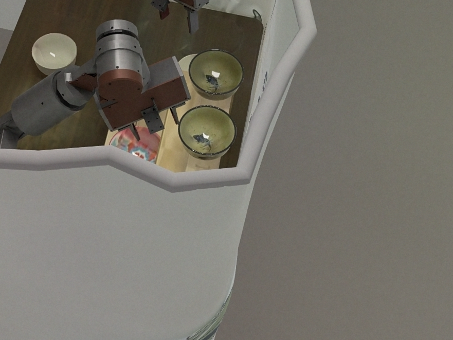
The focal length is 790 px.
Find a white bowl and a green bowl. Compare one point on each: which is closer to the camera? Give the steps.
White bowl: pixel (48, 47), depth ≈ 193.8 cm
Green bowl: pixel (197, 128), depth ≈ 157.7 cm
Compare the depths: 157.7 < 193.8
Answer: green bowl
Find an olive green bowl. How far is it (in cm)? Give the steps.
Location: (217, 81)
Edges: (188, 74), (244, 74)
Size in pixels = 244 − 188 = 56 px
True size ≈ 11.3 cm
Distance from the camera = focal length × true size / size in pixels = 790 × 11.3 / 56 = 159.4 cm
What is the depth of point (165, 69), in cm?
130.5
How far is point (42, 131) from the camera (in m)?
1.270
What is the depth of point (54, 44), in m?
1.940
